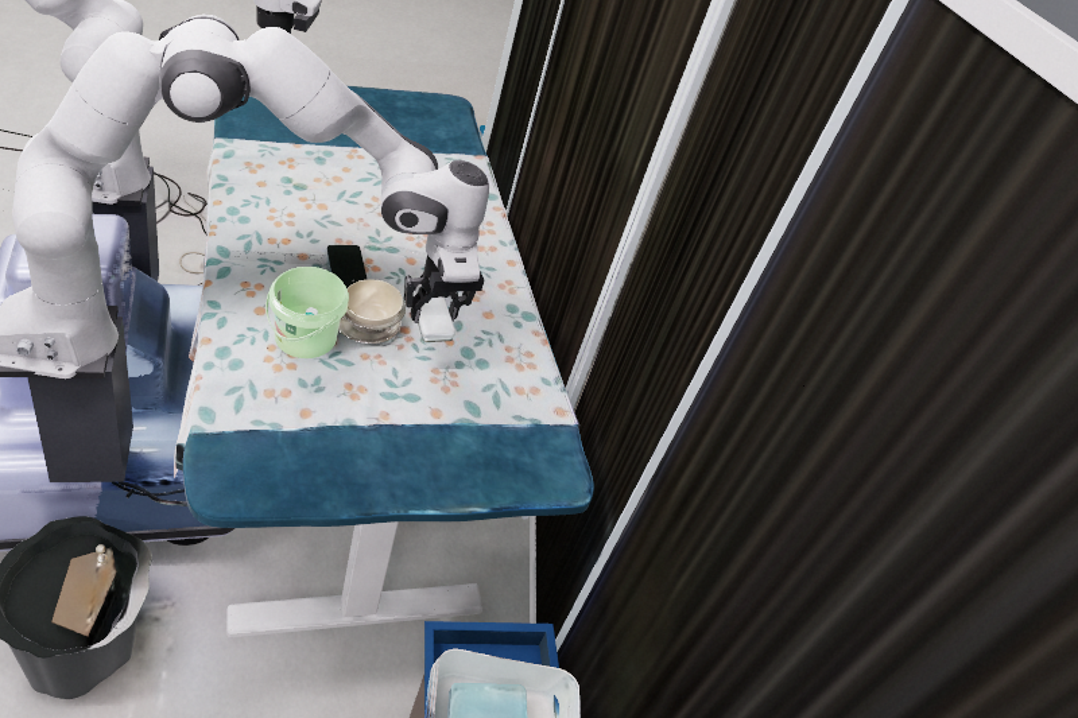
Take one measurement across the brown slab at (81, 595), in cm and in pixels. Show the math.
True size ~ 15.6 cm
Opposite edges: (69, 628), (98, 553)
Apparent size = sqrt((98 - 69)**2 + (628 - 553)**2) = 80 px
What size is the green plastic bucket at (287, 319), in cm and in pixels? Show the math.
True size ~ 17.4 cm
Opposite edges: (289, 354), (319, 268)
Apparent size = sqrt((319 - 289)**2 + (354 - 268)**2) = 91 px
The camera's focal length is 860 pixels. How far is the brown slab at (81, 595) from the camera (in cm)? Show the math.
Distance = focal length * true size / apparent size = 860 * 15.6 / 80 = 167.7 cm
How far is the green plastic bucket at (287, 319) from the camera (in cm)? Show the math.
Distance = focal length * true size / apparent size = 860 * 17.4 / 91 = 164.4 cm
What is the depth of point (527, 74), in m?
2.985
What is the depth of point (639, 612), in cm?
140.2
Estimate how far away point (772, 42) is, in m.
1.213
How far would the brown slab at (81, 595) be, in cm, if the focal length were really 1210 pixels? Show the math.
Distance = focal length * true size / apparent size = 1210 * 15.6 / 80 = 235.9 cm
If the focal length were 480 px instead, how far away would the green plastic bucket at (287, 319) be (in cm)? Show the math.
Distance = focal length * true size / apparent size = 480 * 17.4 / 91 = 91.8 cm
